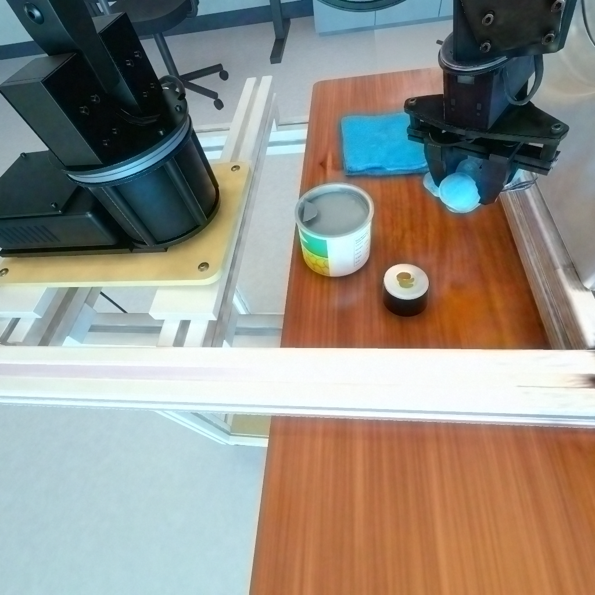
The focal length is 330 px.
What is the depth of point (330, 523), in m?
0.204
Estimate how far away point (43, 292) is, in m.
0.277
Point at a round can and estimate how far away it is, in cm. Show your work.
Location: (346, 255)
Edge pixels: (302, 253), (370, 246)
Span in the image = sqrt((370 - 302)^2 + (253 - 246)^2) = 68 px
Physical span: about 6.0 cm
Distance = focal length * physical span / span in the image = 330 * 6.0 / 68 = 29.1 cm
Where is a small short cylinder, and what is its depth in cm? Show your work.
Location: (412, 286)
Edge pixels: (404, 316), (407, 263)
Span in the image = sqrt((407 - 404)^2 + (316 - 263)^2) = 53 px
Physical span: about 4.3 cm
Distance = focal length * physical span / span in the image = 330 * 4.3 / 53 = 26.8 cm
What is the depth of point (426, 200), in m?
0.338
